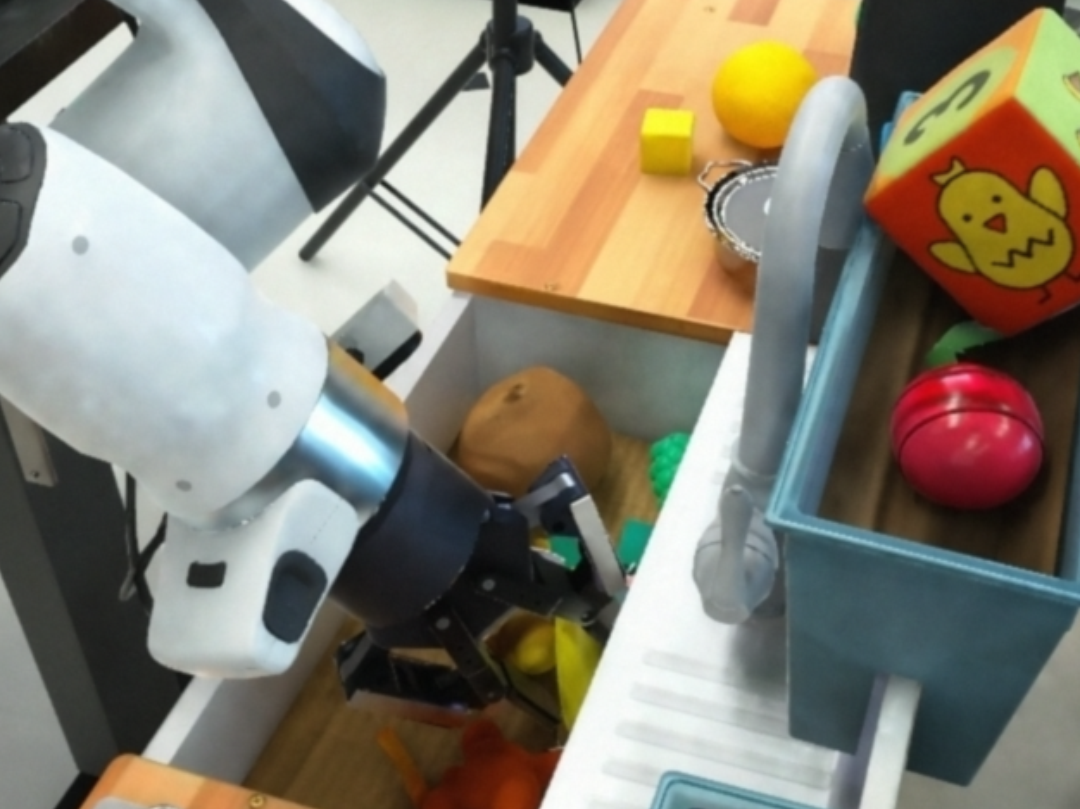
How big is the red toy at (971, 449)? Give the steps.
Actual span ≈ 6.0 cm
Edge pixels: (933, 350), (994, 506)
Span in the image = √((994 - 933)² + (506 - 350)²) = 168 px
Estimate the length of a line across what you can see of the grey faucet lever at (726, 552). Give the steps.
Actual span ≈ 3.3 cm
Edge pixels: (699, 538), (774, 577)
Span in the image = √((774 - 699)² + (577 - 538)²) = 85 px
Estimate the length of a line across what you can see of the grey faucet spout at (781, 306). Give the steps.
Actual span ≈ 14.7 cm
Edge pixels: (738, 445), (853, 82)
Span in the image = √((853 - 738)² + (445 - 82)²) = 381 px
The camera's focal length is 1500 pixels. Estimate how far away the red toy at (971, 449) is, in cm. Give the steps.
Depth = focal length × actual span / span in the image = 1500 × 6.0 / 168 = 53.6 cm
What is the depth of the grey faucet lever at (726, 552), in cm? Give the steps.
Depth = focal length × actual span / span in the image = 1500 × 3.3 / 85 = 58.2 cm
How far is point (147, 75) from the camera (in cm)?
55.7
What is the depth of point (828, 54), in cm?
100.6
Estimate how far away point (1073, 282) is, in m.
0.536
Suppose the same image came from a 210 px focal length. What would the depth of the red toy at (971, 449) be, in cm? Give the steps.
Depth = focal length × actual span / span in the image = 210 × 6.0 / 168 = 7.5 cm
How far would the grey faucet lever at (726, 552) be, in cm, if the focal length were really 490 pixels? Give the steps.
Depth = focal length × actual span / span in the image = 490 × 3.3 / 85 = 19.0 cm
